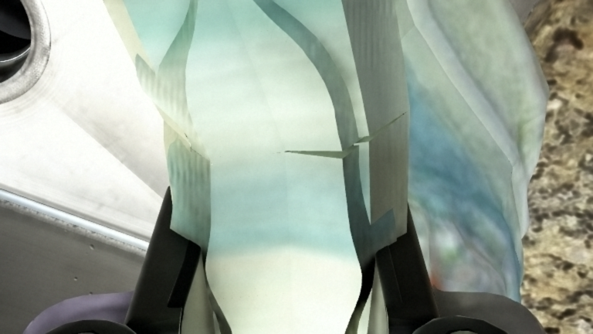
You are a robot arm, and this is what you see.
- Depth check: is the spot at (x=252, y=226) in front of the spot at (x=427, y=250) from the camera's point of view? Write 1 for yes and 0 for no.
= 1
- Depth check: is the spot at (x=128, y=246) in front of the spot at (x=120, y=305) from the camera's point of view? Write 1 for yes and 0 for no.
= 0
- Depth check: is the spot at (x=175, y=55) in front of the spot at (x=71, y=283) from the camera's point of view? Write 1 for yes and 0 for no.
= 1
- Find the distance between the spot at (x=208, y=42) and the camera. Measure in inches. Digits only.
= 2.7
